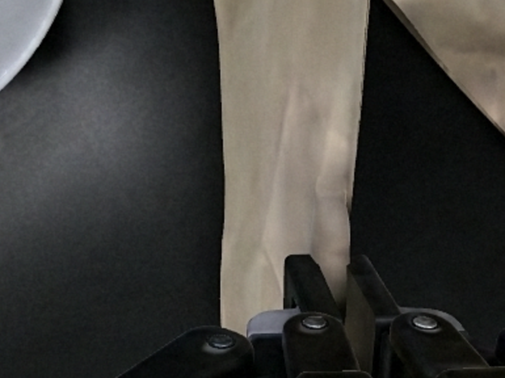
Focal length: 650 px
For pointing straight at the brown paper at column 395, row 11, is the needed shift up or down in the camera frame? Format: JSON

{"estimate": "up"}

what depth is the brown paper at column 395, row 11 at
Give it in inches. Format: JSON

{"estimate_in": 10.4}

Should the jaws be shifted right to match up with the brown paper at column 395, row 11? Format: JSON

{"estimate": true}

